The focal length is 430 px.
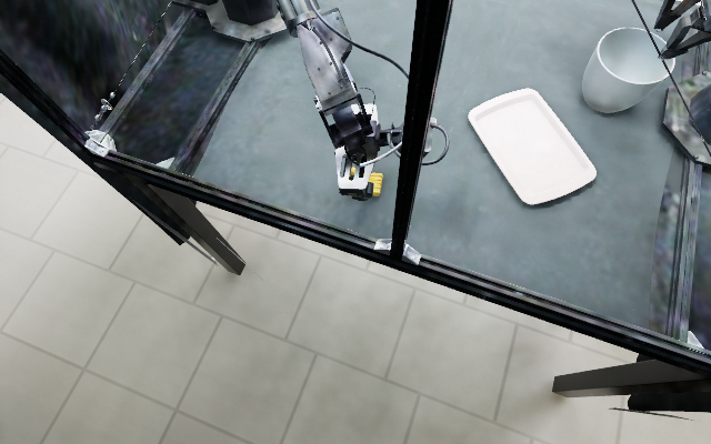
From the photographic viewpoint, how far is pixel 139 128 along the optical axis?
84.4 cm

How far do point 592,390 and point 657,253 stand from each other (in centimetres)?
54.7

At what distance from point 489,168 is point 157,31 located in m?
0.79

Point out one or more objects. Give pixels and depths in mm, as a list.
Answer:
- pale pink board (523,152): 784 mm
- grey container (614,64): 815 mm

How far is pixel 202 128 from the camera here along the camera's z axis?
814 millimetres

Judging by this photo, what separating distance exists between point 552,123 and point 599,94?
0.283ft

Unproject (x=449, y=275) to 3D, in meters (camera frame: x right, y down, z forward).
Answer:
(0.149, 0.085, 0.685)

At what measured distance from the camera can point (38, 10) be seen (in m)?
0.66

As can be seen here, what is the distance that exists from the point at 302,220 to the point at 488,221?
316 mm

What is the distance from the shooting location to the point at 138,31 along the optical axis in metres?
0.91

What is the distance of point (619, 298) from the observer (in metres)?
0.68

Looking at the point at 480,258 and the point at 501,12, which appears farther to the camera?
the point at 501,12

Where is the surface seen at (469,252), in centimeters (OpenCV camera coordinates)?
(18.8, 5.1, 71.7)

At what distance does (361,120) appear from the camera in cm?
58.6

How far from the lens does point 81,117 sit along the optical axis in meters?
0.80

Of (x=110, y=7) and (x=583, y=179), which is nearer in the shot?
(x=583, y=179)

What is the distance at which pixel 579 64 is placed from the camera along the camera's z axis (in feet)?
2.82

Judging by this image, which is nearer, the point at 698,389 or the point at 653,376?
the point at 698,389
